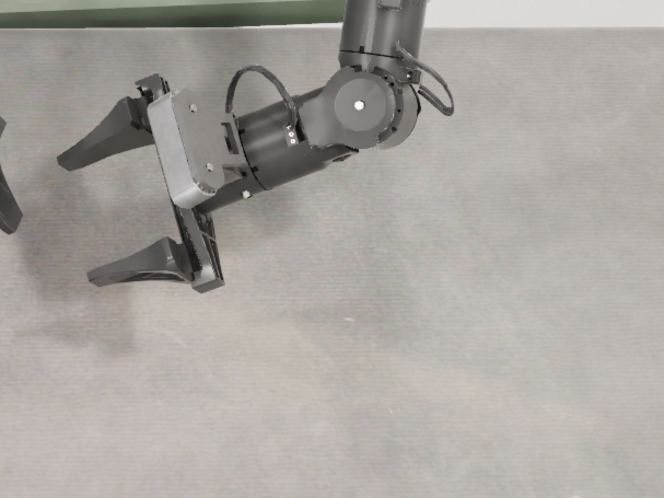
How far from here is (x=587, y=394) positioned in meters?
2.032

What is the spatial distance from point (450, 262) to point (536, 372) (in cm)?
11.6

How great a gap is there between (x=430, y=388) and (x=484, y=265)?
123 mm

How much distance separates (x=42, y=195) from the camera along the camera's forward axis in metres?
2.048

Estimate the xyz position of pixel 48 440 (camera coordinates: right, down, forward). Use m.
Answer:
(-0.215, 0.145, 1.941)

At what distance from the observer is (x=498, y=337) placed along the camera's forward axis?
6.711 ft

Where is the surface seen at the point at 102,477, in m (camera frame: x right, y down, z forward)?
(-0.173, 0.172, 1.933)

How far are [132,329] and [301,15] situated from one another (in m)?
0.363

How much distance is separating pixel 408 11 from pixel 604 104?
424 millimetres

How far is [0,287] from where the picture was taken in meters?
2.001

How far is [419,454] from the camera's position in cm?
198.3

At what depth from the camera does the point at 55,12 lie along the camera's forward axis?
2.152m

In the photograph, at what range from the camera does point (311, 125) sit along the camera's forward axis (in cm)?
179.6

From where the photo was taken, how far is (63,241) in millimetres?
2030

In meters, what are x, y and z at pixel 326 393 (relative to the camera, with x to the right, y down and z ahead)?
(-0.004, 0.112, 1.998)

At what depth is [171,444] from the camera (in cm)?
195.5
